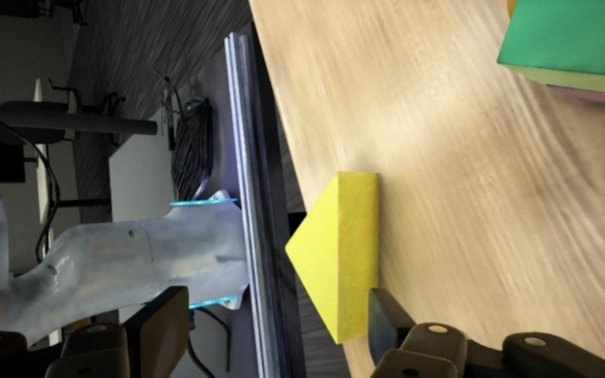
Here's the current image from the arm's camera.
1. Need depth of the surface at <366, 87> from the camera.
a. 43 cm
b. 25 cm
c. 75 cm
b
2. Need depth of the yellow triangular block @ <333, 274> from the camera.
a. 36 cm
b. 22 cm
b
3. Need depth of the surface at <205, 299> from the camera.
a. 32 cm
b. 53 cm
b
4. Need depth of the surface at <546, 327> from the camera.
a. 37 cm
b. 17 cm
b
5. Need depth of the surface at <441, 50> from the camera.
a. 32 cm
b. 21 cm
b
6. Need depth of the surface at <306, 350> from the camera.
a. 101 cm
b. 54 cm
c. 186 cm
c
7. Need depth of the surface at <1, 290> from the camera.
a. 56 cm
b. 19 cm
c. 27 cm
d. 39 cm
d
8. Tell me how far into the scene the surface at <309, 53> sits, measured from the camera.
a. 15 cm
b. 30 cm
b
